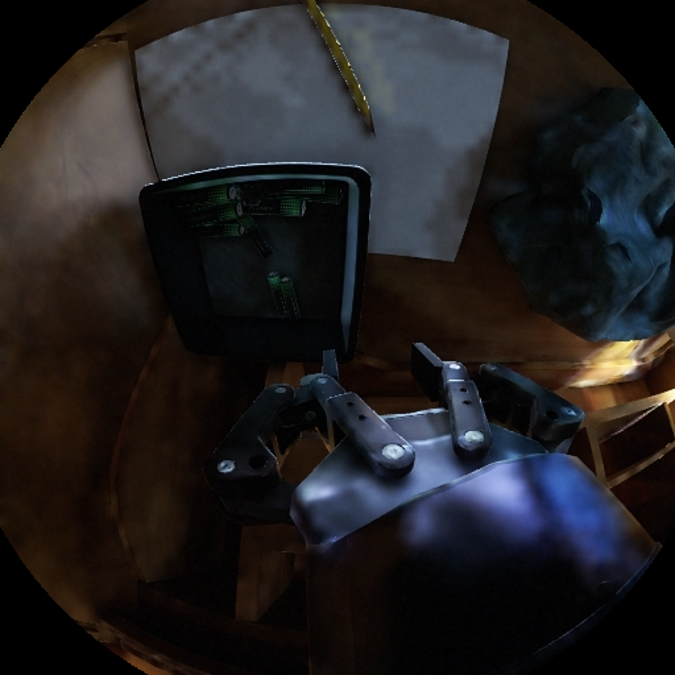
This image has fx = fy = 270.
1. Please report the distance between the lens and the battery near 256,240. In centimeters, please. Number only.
20.9
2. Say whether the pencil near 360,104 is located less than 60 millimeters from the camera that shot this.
no
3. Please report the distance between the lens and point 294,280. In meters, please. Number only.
0.245
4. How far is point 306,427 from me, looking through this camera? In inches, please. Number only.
4.5
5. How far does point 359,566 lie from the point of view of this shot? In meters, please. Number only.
0.030
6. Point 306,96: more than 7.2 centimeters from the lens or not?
yes
